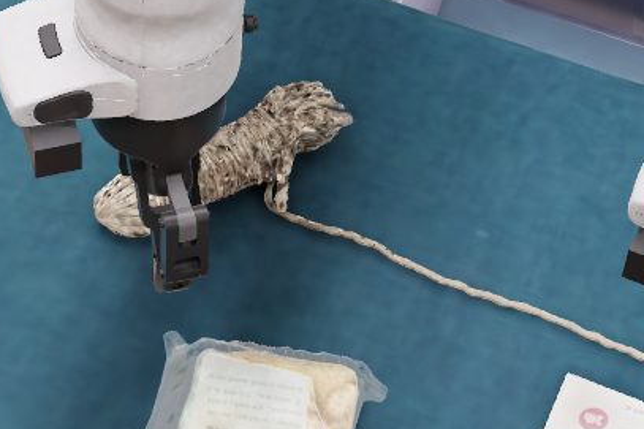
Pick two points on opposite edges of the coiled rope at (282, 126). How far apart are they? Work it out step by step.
Real size ≈ 9.6 cm
Edge pixels: (231, 194), (318, 80)
Apparent size = √((318 − 231)² + (194 − 80)²) = 143 px
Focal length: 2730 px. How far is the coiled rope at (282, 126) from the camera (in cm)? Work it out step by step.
Depth = focal length × real size / apparent size = 2730 × 9.6 / 143 = 183.3 cm
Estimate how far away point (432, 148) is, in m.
1.81
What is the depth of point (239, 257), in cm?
176.0
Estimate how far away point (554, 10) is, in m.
2.07
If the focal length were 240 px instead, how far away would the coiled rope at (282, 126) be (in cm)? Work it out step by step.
Depth = focal length × real size / apparent size = 240 × 9.6 / 143 = 16.1 cm
